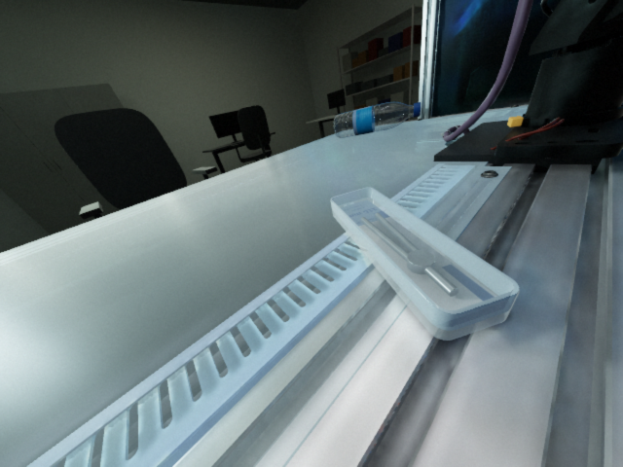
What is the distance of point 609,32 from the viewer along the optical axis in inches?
6.18

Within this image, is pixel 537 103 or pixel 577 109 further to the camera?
pixel 537 103

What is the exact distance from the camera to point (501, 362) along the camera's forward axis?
0.213 feet

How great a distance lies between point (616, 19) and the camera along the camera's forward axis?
15.1cm

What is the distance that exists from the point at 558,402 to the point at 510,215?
0.121 m

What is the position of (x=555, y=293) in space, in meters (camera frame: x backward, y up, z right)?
(-0.079, -0.024, 0.099)

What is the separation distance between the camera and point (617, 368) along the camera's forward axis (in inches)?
2.28

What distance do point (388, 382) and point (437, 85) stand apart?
693 mm

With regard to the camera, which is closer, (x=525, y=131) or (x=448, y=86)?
(x=525, y=131)

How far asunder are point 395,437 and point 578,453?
46 mm

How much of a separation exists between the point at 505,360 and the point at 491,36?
64.9 cm

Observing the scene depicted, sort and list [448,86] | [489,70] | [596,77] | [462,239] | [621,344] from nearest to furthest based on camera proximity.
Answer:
[621,344] < [462,239] < [596,77] < [489,70] < [448,86]

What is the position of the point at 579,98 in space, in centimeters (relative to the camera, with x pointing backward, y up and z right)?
(-17.8, 12.3, 24.5)

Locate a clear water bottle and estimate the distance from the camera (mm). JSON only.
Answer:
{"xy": [367, 116], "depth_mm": 495}

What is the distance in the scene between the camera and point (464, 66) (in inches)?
17.98

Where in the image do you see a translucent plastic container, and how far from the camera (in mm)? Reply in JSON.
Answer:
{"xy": [427, 289], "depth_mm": 72}

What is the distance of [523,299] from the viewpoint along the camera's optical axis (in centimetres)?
8.0

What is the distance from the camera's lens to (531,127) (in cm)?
20.7

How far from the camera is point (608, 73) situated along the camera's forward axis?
164mm
